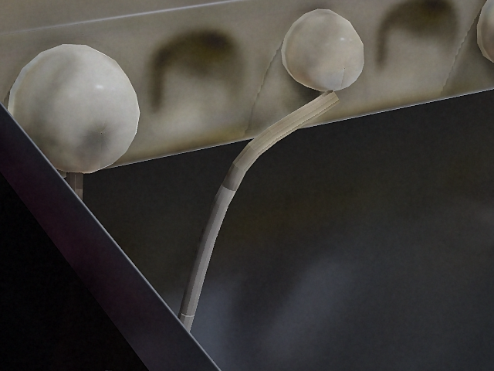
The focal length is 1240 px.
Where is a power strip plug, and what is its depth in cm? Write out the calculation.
Pixel: (316, 36)
Opposite edges: (288, 29), (359, 74)
Apparent span = √((359 − 288)² + (74 − 29)²) = 84 px
Actual span ≈ 2.8 cm
Depth = focal length × actual span / apparent span = 1240 × 2.8 / 84 = 41.3 cm
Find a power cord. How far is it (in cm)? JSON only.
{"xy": [291, 120], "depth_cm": 41.0}
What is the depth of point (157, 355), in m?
0.188
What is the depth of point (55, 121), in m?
0.357
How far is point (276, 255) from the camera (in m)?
0.542
